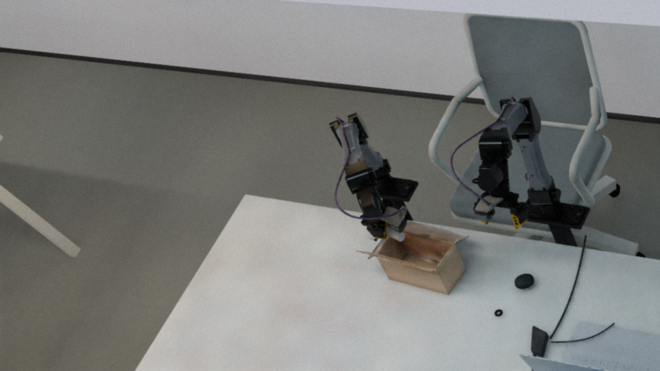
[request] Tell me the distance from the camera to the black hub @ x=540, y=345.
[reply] 13.4 feet
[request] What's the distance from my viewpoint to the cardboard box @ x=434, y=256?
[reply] 14.6 feet
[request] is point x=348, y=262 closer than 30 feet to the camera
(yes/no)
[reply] yes
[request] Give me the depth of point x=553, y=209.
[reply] 14.3 feet
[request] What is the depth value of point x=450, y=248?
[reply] 14.0 feet
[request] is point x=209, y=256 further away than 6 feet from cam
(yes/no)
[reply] yes
